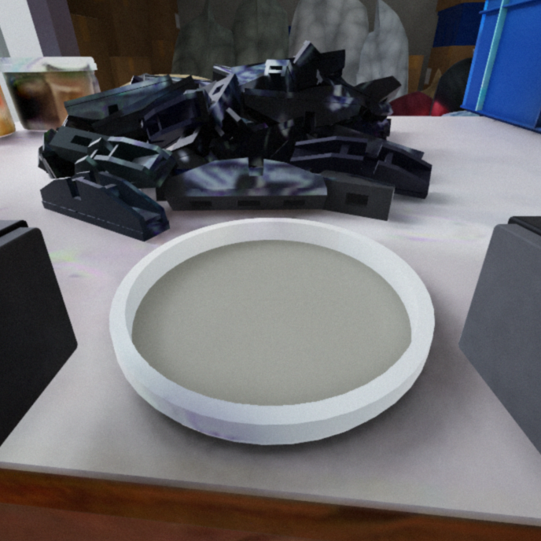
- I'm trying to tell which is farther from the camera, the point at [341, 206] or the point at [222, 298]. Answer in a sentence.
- Comparing the point at [341, 206] with the point at [222, 298], the object at greater depth is the point at [341, 206].
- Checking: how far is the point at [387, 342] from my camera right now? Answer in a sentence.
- The z-distance from the camera to the point at [387, 342] is 8.7 cm.
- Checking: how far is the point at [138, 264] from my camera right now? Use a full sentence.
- The distance from the camera to the point at [138, 264] comes out to 10.4 cm.
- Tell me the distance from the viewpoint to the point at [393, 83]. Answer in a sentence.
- The picture puts the point at [393, 83] at a depth of 24.5 cm.
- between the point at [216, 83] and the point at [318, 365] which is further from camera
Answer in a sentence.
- Between the point at [216, 83] and the point at [318, 365], the one lying at greater depth is the point at [216, 83].
